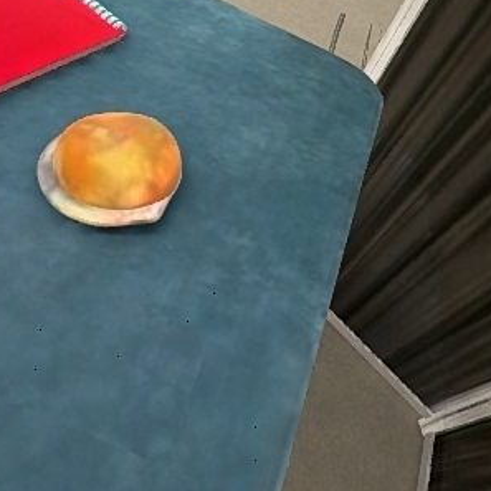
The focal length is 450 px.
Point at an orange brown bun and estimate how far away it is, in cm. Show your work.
Pixel: (124, 181)
Edge pixels: (38, 169), (181, 169)
Size in pixels = 181 − 38 = 143 px
Real size ≈ 9.2 cm
Distance from the camera = focal length × real size ÷ size in pixels = 450 × 9.2 ÷ 143 = 29.0 cm
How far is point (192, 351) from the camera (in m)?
0.269
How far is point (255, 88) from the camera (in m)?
0.440
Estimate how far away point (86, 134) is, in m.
0.282
